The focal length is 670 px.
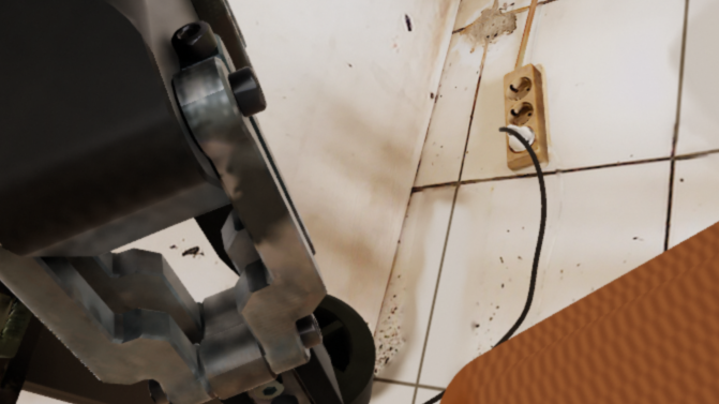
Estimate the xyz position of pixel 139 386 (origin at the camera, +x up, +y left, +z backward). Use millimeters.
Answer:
(-108, 129, -387)

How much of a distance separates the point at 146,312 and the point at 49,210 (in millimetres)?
32

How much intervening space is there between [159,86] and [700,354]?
0.905ft

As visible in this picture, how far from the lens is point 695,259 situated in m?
0.30

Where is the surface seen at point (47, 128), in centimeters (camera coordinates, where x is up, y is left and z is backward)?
(0.8, 3.3, -6.8)

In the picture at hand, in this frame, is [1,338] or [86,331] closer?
[86,331]

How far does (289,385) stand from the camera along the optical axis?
0.13 m

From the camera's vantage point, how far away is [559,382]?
1.041 feet

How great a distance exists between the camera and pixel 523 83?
1046mm

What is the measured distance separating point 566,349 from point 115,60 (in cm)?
29.2

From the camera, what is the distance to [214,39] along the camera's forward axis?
0.08 meters

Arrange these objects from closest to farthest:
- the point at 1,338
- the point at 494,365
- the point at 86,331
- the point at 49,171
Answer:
1. the point at 49,171
2. the point at 86,331
3. the point at 1,338
4. the point at 494,365

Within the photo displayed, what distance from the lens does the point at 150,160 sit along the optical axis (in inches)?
2.74

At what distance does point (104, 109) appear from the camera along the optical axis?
69 millimetres

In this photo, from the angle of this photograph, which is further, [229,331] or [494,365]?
[494,365]

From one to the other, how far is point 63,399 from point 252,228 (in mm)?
404

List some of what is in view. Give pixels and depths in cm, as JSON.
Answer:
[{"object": "tan power strip", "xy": [526, 80], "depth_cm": 103.9}, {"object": "black power cord", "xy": [529, 292], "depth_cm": 86.6}]

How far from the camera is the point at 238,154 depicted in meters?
0.08
